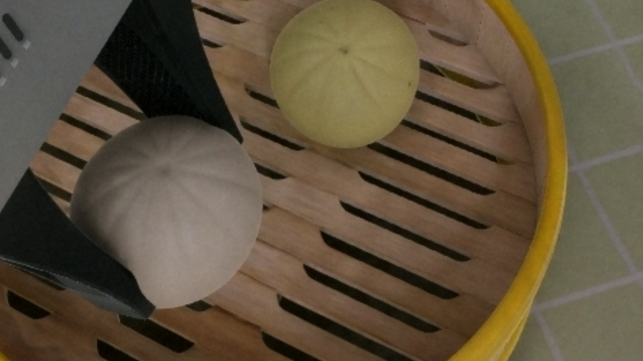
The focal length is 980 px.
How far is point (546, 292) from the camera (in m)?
0.354
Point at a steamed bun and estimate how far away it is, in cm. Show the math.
Location: (150, 220)
Edge pixels: (112, 136), (239, 268)
Apparent span = √((239 - 112)² + (268 - 136)²) = 183 px
Physical span ≈ 4.9 cm
Depth = focal length × physical span / apparent span = 980 × 4.9 / 183 = 26.2 cm
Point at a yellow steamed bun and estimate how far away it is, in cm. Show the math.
Location: (320, 54)
Edge pixels: (269, 72), (419, 72)
Apparent span = 419 - 269 = 150 px
Physical span ≈ 5.3 cm
Depth = focal length × physical span / apparent span = 980 × 5.3 / 150 = 34.6 cm
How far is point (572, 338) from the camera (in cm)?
34.4
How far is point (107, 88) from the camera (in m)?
0.386
